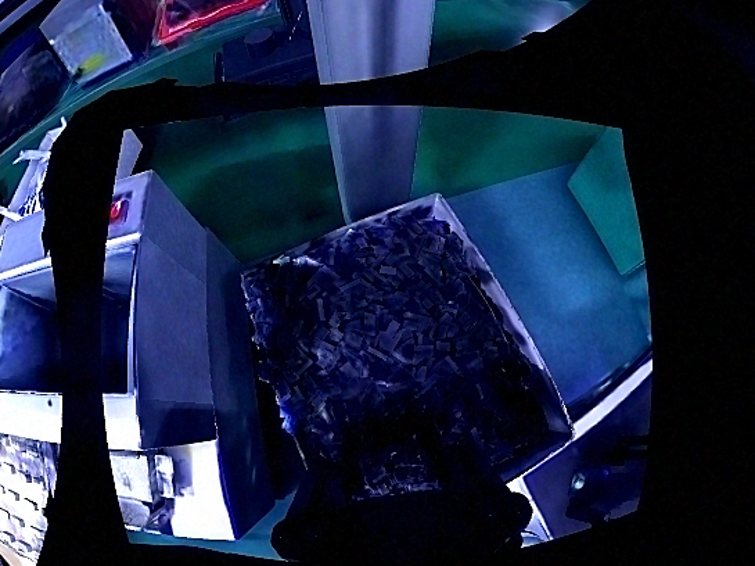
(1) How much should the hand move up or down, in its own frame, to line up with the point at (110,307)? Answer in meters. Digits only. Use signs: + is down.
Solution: -0.055
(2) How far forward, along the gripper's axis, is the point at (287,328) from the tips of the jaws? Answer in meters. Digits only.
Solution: 0.040
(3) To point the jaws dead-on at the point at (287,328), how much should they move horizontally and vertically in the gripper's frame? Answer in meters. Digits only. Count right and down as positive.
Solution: [-0.054, -0.038]
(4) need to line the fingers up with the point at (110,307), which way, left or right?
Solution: left
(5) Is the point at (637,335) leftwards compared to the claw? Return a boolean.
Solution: False
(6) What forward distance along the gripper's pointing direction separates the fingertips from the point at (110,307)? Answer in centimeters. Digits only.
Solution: 2.2
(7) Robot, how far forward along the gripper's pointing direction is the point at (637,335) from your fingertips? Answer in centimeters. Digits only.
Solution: 7.6
